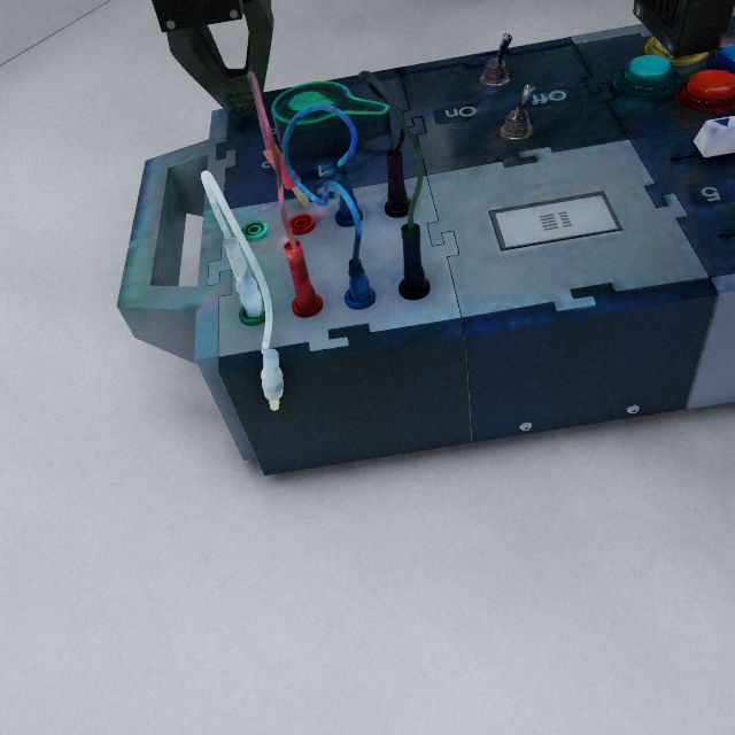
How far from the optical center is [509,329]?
0.309m

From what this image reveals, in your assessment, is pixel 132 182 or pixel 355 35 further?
pixel 355 35

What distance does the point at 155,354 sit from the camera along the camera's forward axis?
17.44 inches

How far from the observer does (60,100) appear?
2.180 ft

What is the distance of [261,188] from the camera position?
395 mm

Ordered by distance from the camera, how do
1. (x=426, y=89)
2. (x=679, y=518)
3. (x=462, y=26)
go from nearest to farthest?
(x=679, y=518) < (x=426, y=89) < (x=462, y=26)

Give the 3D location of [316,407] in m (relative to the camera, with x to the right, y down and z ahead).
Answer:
(-0.022, 0.017, 0.335)

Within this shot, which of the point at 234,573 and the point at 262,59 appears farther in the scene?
the point at 262,59

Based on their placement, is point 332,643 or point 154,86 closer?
point 332,643

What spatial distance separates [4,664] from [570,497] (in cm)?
25.4

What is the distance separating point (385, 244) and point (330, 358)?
0.230ft

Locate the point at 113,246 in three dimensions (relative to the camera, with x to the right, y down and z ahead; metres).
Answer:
(-0.169, -0.080, 0.516)

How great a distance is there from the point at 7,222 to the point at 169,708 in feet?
1.260

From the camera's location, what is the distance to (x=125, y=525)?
0.369 m

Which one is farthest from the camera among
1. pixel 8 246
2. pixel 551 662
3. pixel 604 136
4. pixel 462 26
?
pixel 462 26

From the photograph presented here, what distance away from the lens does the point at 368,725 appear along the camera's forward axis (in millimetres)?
294

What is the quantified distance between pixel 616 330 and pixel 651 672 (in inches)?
5.18

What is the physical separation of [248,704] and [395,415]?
5.18 inches

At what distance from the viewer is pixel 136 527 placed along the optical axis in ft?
1.205

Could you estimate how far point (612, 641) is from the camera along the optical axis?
0.990 feet

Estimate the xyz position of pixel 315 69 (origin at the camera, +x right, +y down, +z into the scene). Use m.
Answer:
(-0.043, -0.244, 0.637)

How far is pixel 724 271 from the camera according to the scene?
31.2 cm

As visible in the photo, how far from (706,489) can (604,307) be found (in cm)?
9.8
